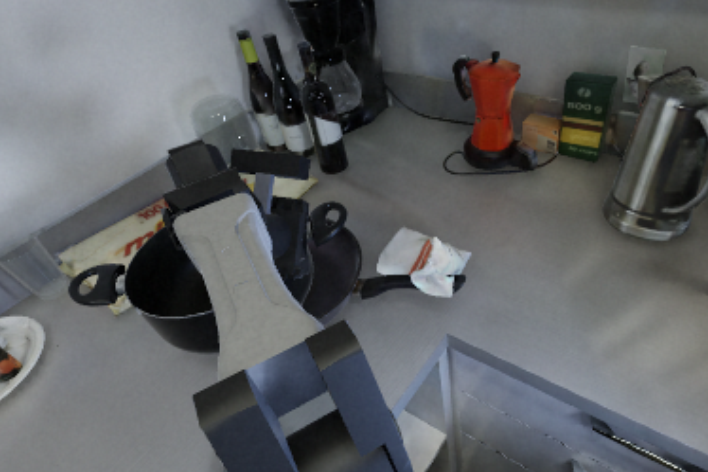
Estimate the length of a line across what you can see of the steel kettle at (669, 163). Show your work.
Actual span ≈ 28.9 cm
Endpoints: (648, 240), (694, 75)
Apparent span = √((694 - 648)² + (240 - 75)²) = 171 px
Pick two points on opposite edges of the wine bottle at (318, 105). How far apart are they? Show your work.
Actual span ≈ 30.2 cm
Endpoints: (302, 41), (335, 174)
Apparent span = √((335 - 302)² + (174 - 41)²) = 137 px
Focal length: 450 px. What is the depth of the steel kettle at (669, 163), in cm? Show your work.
Depth = focal length × actual span / apparent span = 450 × 28.9 / 171 = 76.1 cm
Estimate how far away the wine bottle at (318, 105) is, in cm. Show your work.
Depth = focal length × actual span / apparent span = 450 × 30.2 / 137 = 99.2 cm
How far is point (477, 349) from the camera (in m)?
0.739
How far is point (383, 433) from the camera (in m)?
0.270
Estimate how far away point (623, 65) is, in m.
0.961
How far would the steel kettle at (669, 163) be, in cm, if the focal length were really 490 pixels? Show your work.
Depth = focal length × actual span / apparent span = 490 × 28.9 / 171 = 82.8 cm
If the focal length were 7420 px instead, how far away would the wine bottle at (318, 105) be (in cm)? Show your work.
Depth = focal length × actual span / apparent span = 7420 × 30.2 / 137 = 1635.6 cm
